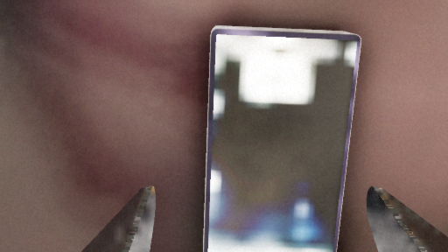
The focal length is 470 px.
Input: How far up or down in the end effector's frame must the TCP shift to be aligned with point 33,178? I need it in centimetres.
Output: The gripper's vertical error to point 33,178, expressed in its own frame, is 4.6 cm down.
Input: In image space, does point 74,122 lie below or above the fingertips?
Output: In the photo, point 74,122 is above the fingertips.
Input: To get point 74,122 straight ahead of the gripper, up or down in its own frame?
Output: To aim directly at point 74,122, the end effector must shift, in its own frame, down.
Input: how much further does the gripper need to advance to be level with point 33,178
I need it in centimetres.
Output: Along the gripper's pointing direction, point 33,178 lies ahead of the fingertips by 7.7 cm.
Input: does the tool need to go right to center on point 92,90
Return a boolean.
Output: False
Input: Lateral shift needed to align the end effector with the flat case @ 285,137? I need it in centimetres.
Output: The horizontal offset in the image from the tool tip to the flat case @ 285,137 is 1.4 cm right.
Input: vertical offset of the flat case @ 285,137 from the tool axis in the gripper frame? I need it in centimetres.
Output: The up/down offset of the flat case @ 285,137 from the tool axis, in the gripper frame, is 1.9 cm down.
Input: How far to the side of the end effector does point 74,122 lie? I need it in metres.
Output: Measured left/right from the fingertips, point 74,122 sits 0.068 m left.
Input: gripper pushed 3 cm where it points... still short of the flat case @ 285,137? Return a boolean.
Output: True
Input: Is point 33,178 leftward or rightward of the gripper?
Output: To line up with point 33,178, the gripper must shift left.
